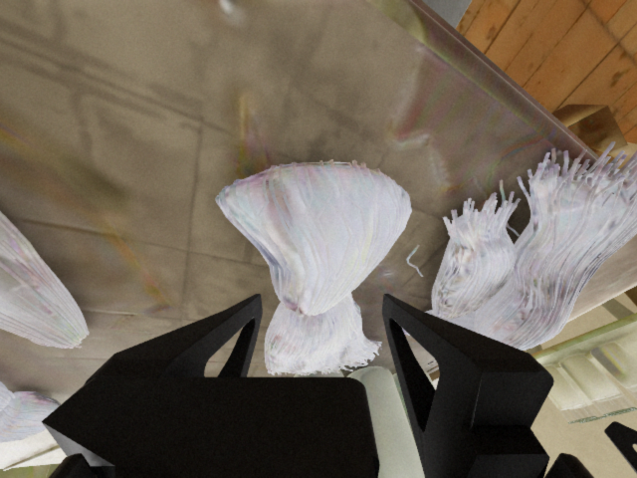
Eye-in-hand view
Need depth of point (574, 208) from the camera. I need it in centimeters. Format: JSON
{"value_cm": 13.2}
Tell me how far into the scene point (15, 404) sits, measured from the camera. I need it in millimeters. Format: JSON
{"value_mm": 223}
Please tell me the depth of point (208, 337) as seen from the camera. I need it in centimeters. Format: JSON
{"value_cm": 7.8}
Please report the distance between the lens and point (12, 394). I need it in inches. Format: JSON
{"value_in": 8.6}
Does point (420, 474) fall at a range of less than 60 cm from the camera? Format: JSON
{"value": true}
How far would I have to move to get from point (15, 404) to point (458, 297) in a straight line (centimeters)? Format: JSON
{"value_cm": 42.7}
